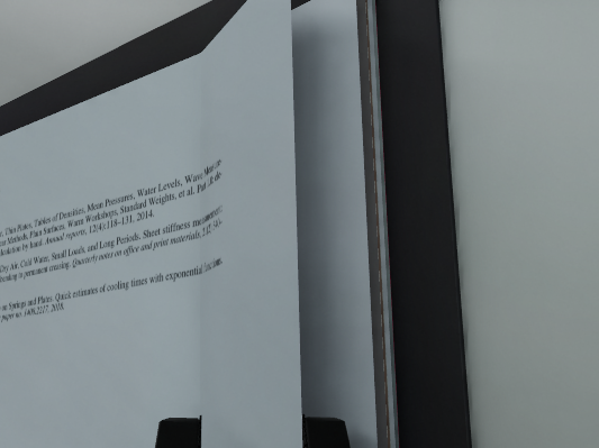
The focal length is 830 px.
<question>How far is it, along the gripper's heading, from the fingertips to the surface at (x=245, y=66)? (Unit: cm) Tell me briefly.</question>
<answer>Roughly 7.3 cm ahead of the tips.</answer>
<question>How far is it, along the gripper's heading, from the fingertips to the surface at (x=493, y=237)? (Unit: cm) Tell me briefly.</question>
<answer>Roughly 2.3 cm ahead of the tips.</answer>
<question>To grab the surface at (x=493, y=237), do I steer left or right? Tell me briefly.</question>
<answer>The answer is right.</answer>
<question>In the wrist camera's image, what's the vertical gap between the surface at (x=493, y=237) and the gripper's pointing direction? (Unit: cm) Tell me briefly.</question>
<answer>3.5 cm up in the tool frame.</answer>
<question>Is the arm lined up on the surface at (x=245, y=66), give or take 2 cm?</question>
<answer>no</answer>
